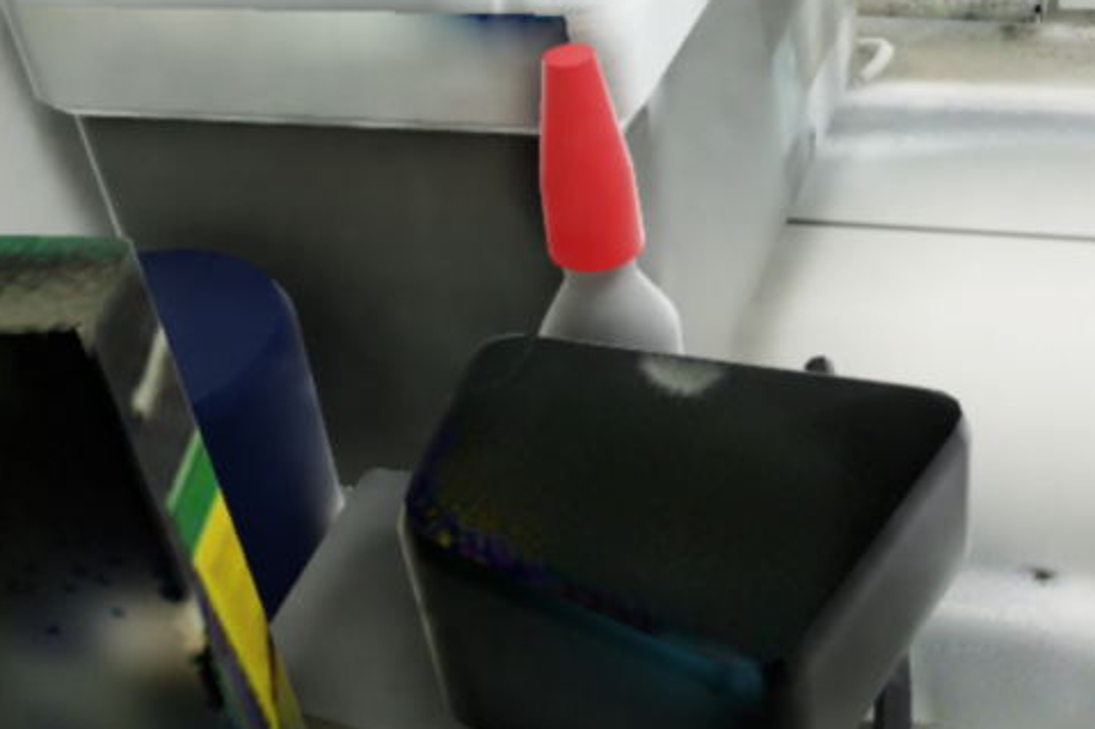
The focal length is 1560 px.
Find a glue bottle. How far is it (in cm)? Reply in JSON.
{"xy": [602, 215], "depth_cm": 24.6}
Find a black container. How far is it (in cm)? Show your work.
Pixel: (721, 524)
Edge pixels: (402, 546), (930, 616)
Apparent span = sqrt((930 - 402)^2 + (616 - 546)^2) = 533 px
Real span: about 7.9 cm
Depth = focal length * real span / apparent span = 1560 * 7.9 / 533 = 23.1 cm
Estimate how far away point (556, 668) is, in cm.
21.2
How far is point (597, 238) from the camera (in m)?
0.248
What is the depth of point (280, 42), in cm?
26.5
